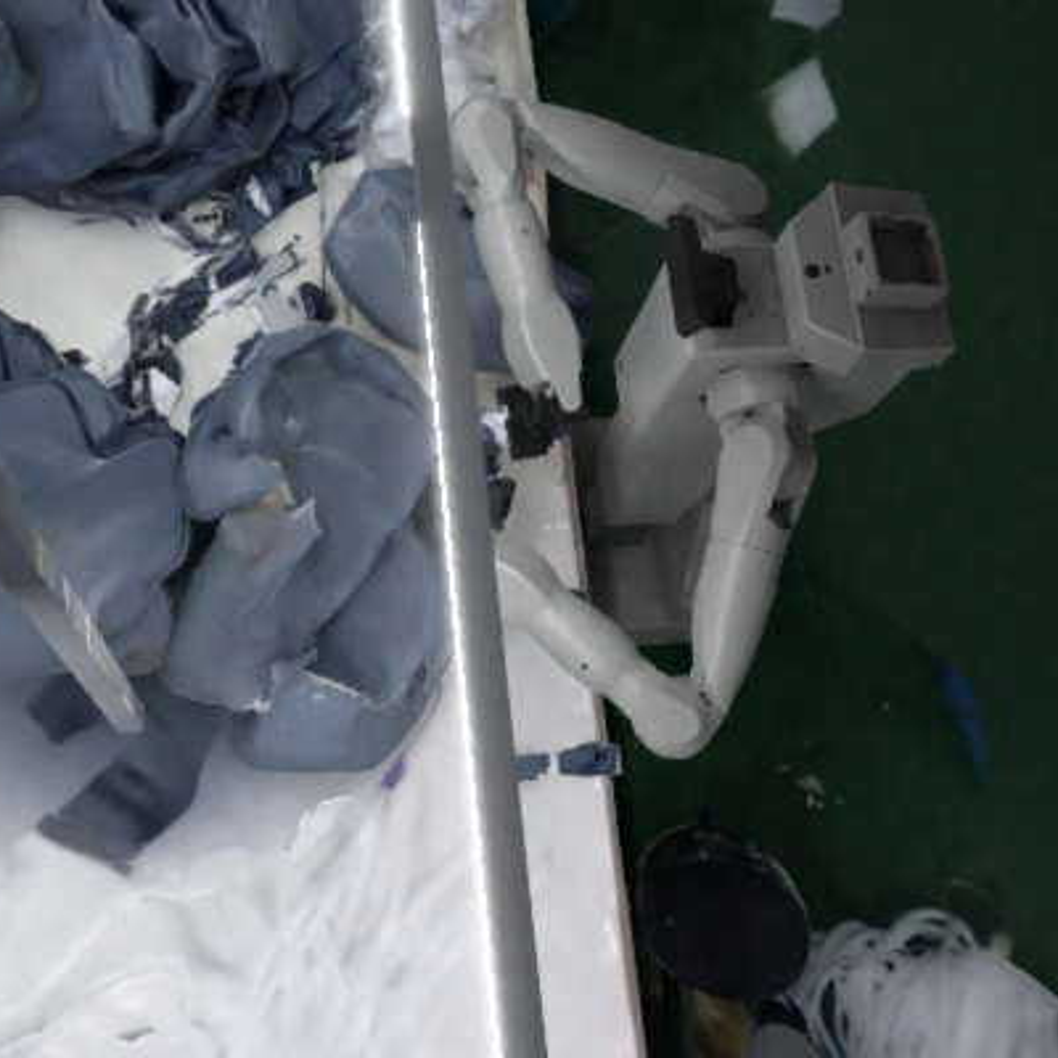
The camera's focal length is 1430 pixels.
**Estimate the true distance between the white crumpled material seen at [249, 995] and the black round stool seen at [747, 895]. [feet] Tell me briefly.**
Roughly 3 feet in a straight line.

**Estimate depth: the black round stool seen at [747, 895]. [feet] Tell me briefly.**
Maybe 9 feet.

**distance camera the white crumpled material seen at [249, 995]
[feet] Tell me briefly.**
Maybe 8 feet.

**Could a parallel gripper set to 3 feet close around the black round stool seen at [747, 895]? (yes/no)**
Yes.

